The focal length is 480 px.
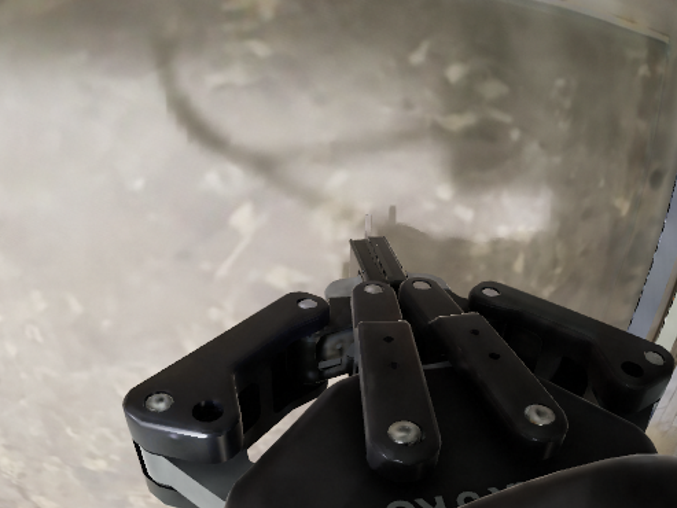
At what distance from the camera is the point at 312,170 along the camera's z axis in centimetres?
18.8

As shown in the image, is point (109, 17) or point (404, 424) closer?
point (404, 424)

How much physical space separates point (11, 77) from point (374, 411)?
18.6cm

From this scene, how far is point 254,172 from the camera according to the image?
0.607ft

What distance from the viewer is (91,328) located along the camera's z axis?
0.203m

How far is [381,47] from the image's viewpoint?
0.563 feet

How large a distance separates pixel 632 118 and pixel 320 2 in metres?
0.155

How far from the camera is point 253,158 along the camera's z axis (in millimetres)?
183

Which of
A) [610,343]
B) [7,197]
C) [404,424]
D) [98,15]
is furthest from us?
[7,197]

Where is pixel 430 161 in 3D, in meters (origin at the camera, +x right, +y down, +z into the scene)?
(0.038, -0.038, 0.193)

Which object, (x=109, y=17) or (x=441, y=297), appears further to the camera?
(x=109, y=17)

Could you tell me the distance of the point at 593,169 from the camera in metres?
0.204

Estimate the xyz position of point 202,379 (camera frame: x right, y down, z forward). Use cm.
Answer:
(-2.6, 2.5, 8.9)

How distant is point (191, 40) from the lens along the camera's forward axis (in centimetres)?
16.1

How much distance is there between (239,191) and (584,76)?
0.524ft

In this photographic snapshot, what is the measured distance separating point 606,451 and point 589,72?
0.565 feet

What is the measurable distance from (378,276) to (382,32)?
9.6 centimetres

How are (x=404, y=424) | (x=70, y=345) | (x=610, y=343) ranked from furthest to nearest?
(x=70, y=345) → (x=610, y=343) → (x=404, y=424)

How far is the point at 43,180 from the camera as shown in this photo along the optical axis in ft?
0.566

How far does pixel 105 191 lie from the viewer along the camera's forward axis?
7.05 inches

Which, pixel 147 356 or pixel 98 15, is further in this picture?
pixel 147 356

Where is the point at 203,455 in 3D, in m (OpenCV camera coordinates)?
(-0.023, 0.036, 0.078)

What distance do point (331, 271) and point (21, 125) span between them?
148mm
